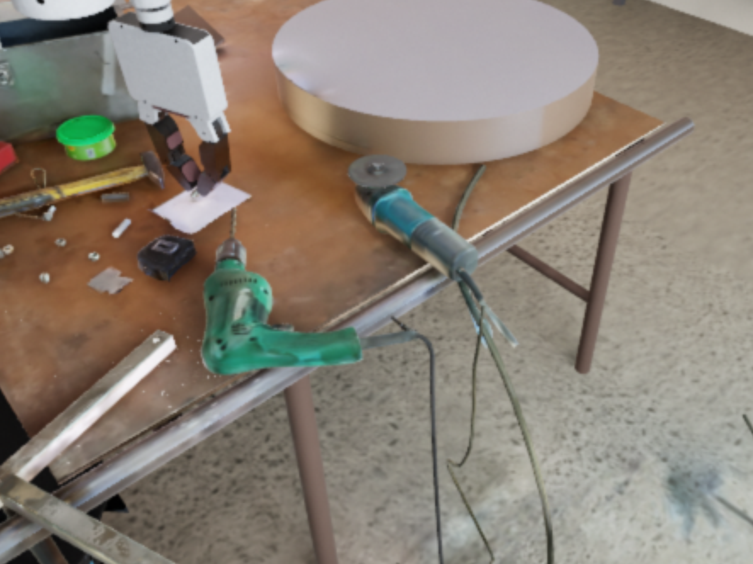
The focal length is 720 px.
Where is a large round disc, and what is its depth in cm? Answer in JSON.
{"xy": [529, 95], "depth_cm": 137.0}
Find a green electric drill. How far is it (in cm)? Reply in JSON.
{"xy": [264, 345], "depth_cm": 91.7}
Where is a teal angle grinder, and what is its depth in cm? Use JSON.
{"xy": [396, 201], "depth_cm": 113.5}
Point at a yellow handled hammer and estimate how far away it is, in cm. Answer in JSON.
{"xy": [0, 211], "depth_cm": 116.8}
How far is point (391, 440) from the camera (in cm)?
172.4
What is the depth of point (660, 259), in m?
2.282
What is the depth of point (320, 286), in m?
1.079
